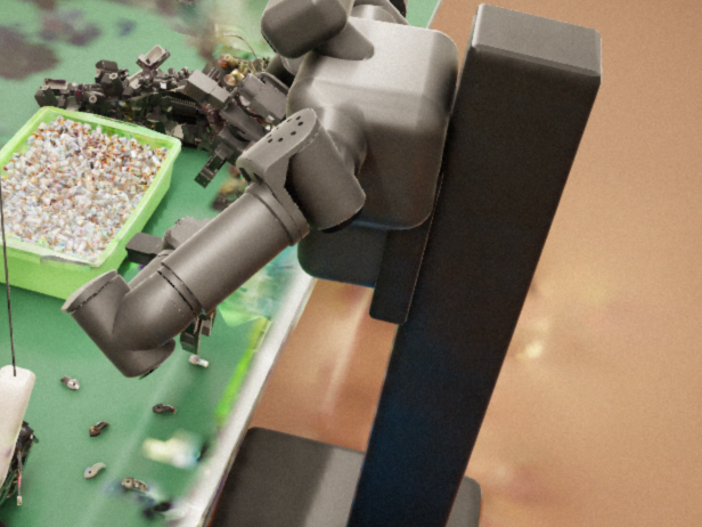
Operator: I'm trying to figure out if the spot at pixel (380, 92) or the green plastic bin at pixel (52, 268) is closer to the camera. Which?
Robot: spot at pixel (380, 92)
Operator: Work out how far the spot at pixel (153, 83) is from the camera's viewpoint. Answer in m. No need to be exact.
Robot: 2.2
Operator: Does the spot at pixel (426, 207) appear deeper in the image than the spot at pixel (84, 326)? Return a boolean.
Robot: true
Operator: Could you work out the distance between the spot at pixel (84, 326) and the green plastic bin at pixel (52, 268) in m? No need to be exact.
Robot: 0.6
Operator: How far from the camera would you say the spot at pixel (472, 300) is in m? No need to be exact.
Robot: 1.6
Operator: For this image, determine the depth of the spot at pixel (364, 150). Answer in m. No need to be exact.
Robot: 1.4
